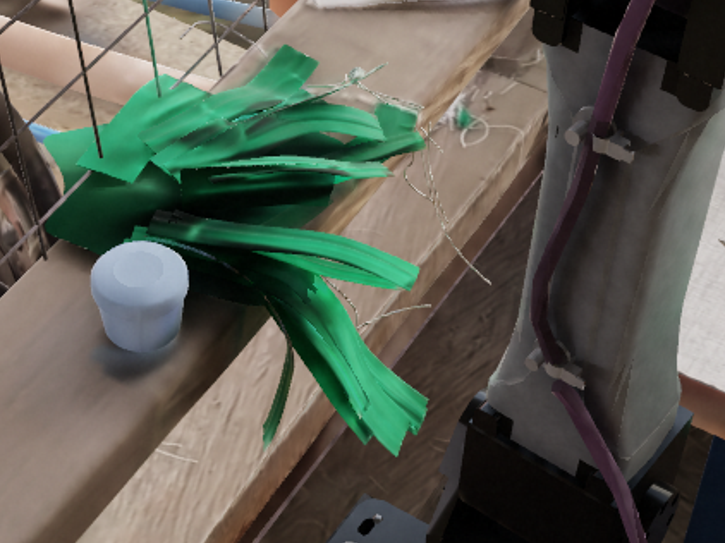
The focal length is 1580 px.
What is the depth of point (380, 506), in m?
0.75
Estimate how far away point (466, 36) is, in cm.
95.9
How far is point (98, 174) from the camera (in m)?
0.84
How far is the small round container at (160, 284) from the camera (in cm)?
76.9
